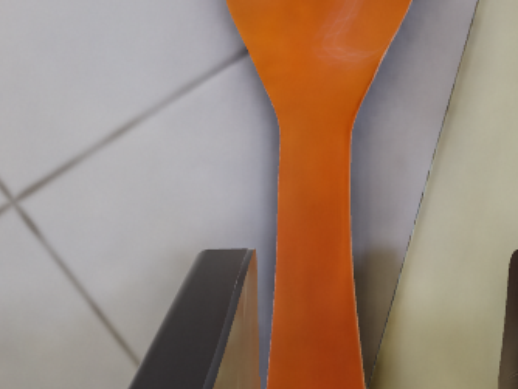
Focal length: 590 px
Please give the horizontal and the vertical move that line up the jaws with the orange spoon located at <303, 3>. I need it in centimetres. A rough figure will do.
1 centimeter to the left, then 4 centimeters up
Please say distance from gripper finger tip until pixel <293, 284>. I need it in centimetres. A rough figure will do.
Around 4 centimeters
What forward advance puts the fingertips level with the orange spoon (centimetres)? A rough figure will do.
Around 4 centimeters
